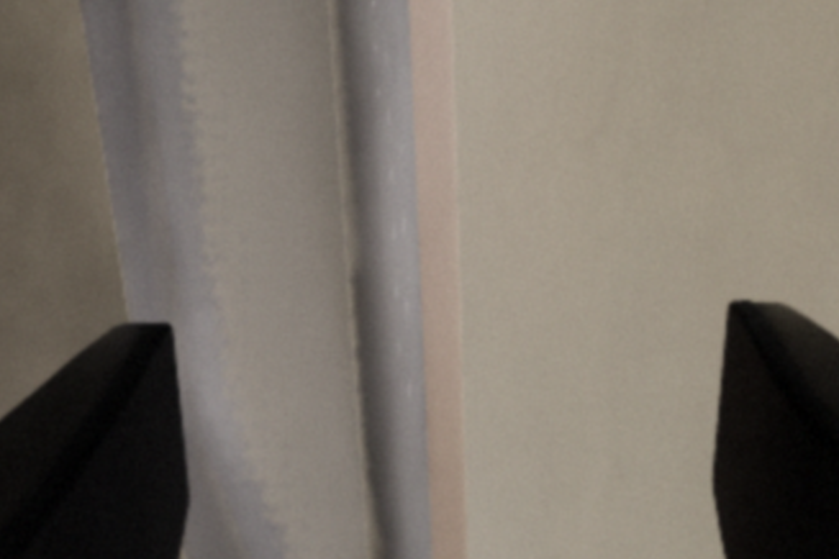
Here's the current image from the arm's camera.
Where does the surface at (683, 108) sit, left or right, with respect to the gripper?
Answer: right
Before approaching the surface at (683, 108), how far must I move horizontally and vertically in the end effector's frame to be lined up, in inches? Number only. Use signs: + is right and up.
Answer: 2.8, -2.4
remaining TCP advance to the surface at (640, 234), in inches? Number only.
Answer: 8.5
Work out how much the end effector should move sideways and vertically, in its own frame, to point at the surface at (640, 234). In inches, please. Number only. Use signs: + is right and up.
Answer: 2.2, -3.5
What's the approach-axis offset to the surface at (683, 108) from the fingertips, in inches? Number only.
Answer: 9.5
